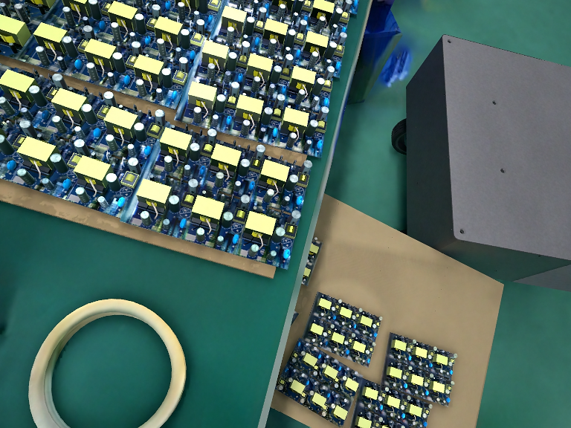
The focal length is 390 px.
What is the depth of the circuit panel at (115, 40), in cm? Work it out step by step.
True span ≈ 13.3 cm
Endpoints: (53, 21), (191, 65)
Span in pixels = √((191 - 53)² + (65 - 21)²) = 145 px
Distance = focal length · true span / span in pixels = 390 · 13.3 / 145 = 35.8 cm
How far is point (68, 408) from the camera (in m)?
0.254
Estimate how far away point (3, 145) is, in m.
0.287
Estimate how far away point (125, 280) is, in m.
0.290
